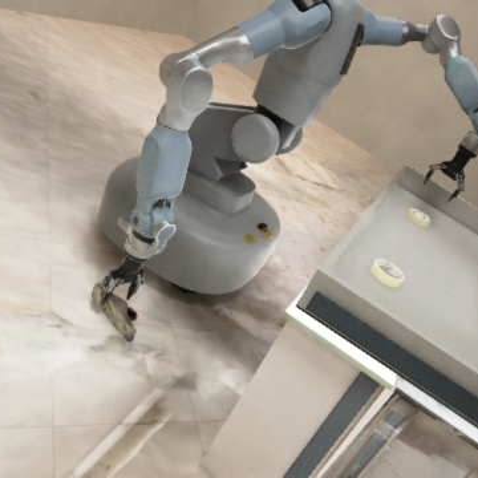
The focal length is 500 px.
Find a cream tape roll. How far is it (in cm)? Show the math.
Pixel: (388, 278)
Edges: (375, 261), (399, 285)
Apparent span = sqrt((399 - 375)^2 + (285 - 261)^2) = 34 px
True span: about 9.0 cm
Depth = focal length * true span / apparent span = 500 * 9.0 / 34 = 132.4 cm
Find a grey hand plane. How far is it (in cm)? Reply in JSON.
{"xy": [121, 316], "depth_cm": 133.8}
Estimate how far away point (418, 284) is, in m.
1.318
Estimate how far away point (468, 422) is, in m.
0.921
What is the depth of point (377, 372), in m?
0.911
